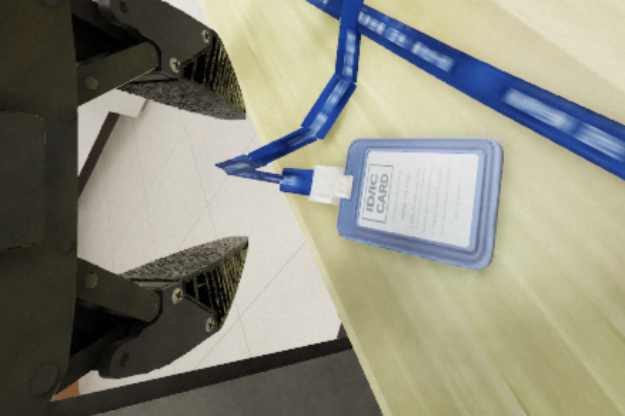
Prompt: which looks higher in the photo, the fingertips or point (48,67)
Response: Point (48,67)

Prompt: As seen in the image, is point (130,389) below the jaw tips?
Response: Yes

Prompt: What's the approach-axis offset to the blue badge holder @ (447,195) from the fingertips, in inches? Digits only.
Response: 1.2

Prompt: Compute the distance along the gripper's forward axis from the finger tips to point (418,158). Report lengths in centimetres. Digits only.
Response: 4.4

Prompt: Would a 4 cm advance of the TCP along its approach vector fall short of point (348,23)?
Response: Yes

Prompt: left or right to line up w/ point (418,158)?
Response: right

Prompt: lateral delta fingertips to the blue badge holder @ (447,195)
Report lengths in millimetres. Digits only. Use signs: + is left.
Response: -105

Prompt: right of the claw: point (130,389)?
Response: No

